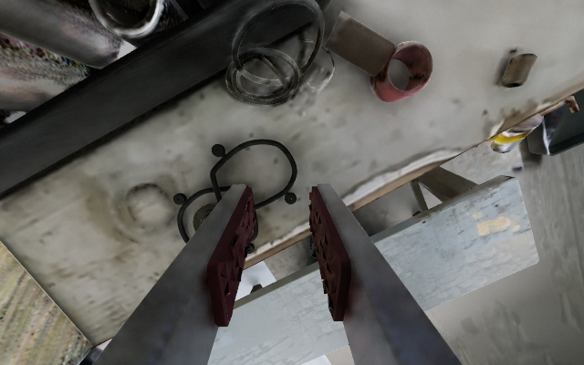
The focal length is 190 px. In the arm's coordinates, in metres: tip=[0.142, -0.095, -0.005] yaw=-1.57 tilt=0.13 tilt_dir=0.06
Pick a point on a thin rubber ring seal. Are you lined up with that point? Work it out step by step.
Thin rubber ring seal: pixel (177, 197)
Spot straight below the gripper: (282, 192)
Gap right in the image ≈ -0.052 m
Gap up in the image ≈ -0.003 m
Image right, in the arm's axes = (cos(yaw), sin(yaw)) = (cos(-1.57), sin(-1.57)) = (0.001, -1.000)
Image up, in the arm's axes = (-sin(yaw), cos(yaw)) = (1.000, 0.001)
Move = gap right · image right + gap up · image up = -0.052 · (0.001, -1.000) + (-0.003) · (1.000, 0.001) = (-0.003, 0.052) m
New position = tip + move = (0.142, -0.095) + (-0.003, 0.052) = (0.139, -0.043) m
Length of the move = √((-0.003)² + 0.052²) = 0.052 m
Lined up (within 0.02 m)? 0.052 ≥ 0.02, so no
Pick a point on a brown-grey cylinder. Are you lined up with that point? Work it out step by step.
Brown-grey cylinder: pixel (361, 42)
Spot straight below the gripper: (282, 192)
Gap right in the image ≈ 0.030 m
Gap up in the image ≈ 0.061 m
Image right, in the arm's axes = (cos(yaw), sin(yaw)) = (cos(-1.57), sin(-1.57)) = (0.001, -1.000)
Image up, in the arm's axes = (-sin(yaw), cos(yaw)) = (1.000, 0.001)
Move = gap right · image right + gap up · image up = 0.030 · (0.001, -1.000) + 0.061 · (1.000, 0.001) = (0.061, -0.030) m
New position = tip + move = (0.142, -0.095) + (0.061, -0.030) = (0.203, -0.125) m
Length of the move = √(0.061² + (-0.030)²) = 0.068 m
Lined up (within 0.02 m)? 0.068 ≥ 0.02, so no
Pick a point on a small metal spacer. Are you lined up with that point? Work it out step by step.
Small metal spacer: pixel (525, 64)
Spot straight below the gripper: (282, 192)
Gap right in the image ≈ 0.101 m
Gap up in the image ≈ 0.056 m
Image right, in the arm's axes = (cos(yaw), sin(yaw)) = (cos(-1.57), sin(-1.57)) = (0.001, -1.000)
Image up, in the arm's axes = (-sin(yaw), cos(yaw)) = (1.000, 0.001)
Move = gap right · image right + gap up · image up = 0.101 · (0.001, -1.000) + 0.056 · (1.000, 0.001) = (0.056, -0.101) m
New position = tip + move = (0.142, -0.095) + (0.056, -0.101) = (0.198, -0.196) m
Length of the move = √(0.056² + (-0.101)²) = 0.115 m
Lined up (within 0.02 m)? 0.115 ≥ 0.02, so no
